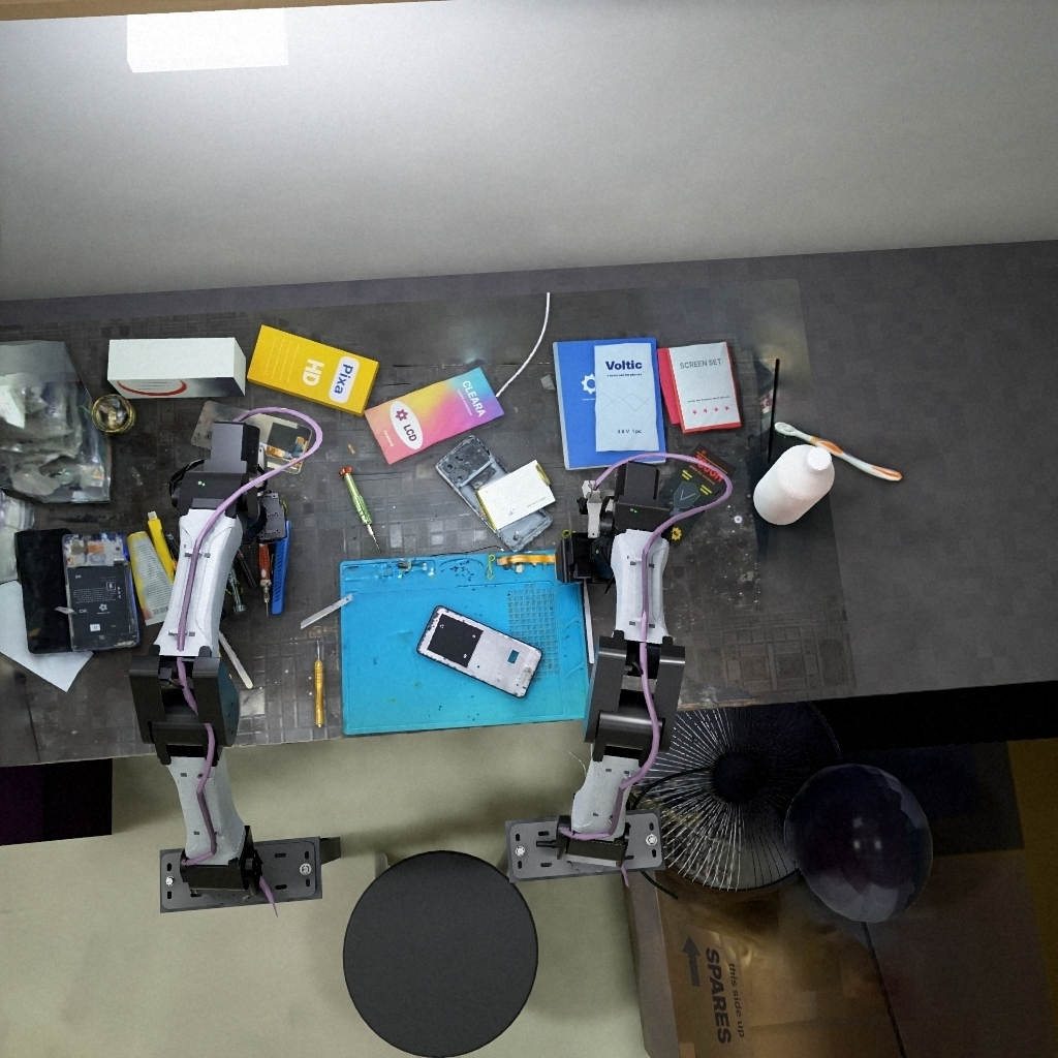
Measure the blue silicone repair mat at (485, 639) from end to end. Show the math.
Actual size ≈ 33.8 cm
Opposite edges: (342, 648), (584, 634)
Apparent size = √((584 - 342)² + (648 - 634)²) = 242 px
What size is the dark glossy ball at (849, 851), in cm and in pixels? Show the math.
Actual size ≈ 21.0 cm
Opposite edges: (812, 890), (910, 791)
Apparent size = √((910 - 812)² + (890 - 791)²) = 139 px
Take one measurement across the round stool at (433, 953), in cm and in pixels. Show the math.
Actual size ≈ 31.7 cm
Opposite edges: (343, 960), (538, 946)
Apparent size = √((538 - 343)² + (960 - 946)²) = 196 px
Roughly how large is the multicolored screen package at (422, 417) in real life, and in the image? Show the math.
Actual size ≈ 18.4 cm
Opposite edges: (376, 438), (491, 388)
Apparent size = √((491 - 376)² + (438 - 388)²) = 125 px
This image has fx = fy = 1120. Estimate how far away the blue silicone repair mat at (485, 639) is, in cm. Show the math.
Depth = focal length × actual size / apparent size = 1120 × 33.8 / 242 = 156.4 cm
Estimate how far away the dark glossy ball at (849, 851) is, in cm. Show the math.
Depth = focal length × actual size / apparent size = 1120 × 21.0 / 139 = 169.2 cm
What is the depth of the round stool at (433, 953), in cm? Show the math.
Depth = focal length × actual size / apparent size = 1120 × 31.7 / 196 = 181.1 cm
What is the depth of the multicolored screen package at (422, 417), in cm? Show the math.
Depth = focal length × actual size / apparent size = 1120 × 18.4 / 125 = 164.9 cm
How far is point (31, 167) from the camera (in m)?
1.374
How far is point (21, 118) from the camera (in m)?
1.278
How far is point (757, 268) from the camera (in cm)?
171.8
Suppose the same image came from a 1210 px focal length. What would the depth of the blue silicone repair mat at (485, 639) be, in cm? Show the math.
Depth = focal length × actual size / apparent size = 1210 × 33.8 / 242 = 169.0 cm
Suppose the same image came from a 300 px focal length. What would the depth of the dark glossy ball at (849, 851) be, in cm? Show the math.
Depth = focal length × actual size / apparent size = 300 × 21.0 / 139 = 45.3 cm
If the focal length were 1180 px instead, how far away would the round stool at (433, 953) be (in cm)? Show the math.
Depth = focal length × actual size / apparent size = 1180 × 31.7 / 196 = 190.8 cm
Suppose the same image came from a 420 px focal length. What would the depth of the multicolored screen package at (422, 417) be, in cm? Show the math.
Depth = focal length × actual size / apparent size = 420 × 18.4 / 125 = 61.8 cm
